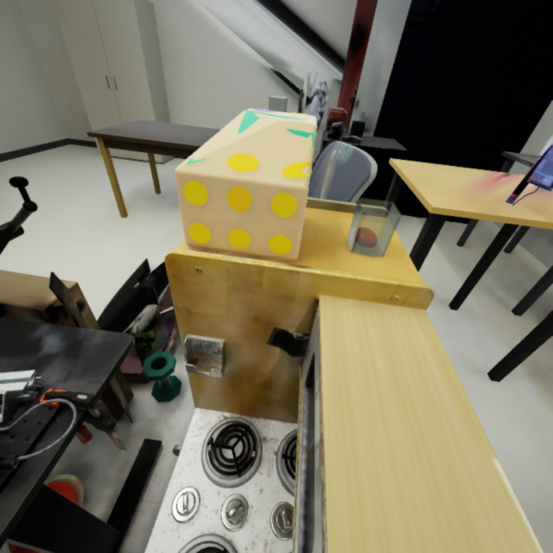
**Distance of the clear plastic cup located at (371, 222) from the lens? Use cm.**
40.0 centimetres.

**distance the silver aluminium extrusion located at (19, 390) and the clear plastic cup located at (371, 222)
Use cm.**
66.7 centimetres.

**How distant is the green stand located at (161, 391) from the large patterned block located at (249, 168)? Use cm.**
121.2 centimetres.

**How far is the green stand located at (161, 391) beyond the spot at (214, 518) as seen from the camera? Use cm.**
71.8 centimetres.

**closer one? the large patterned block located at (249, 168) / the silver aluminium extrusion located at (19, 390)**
The large patterned block.

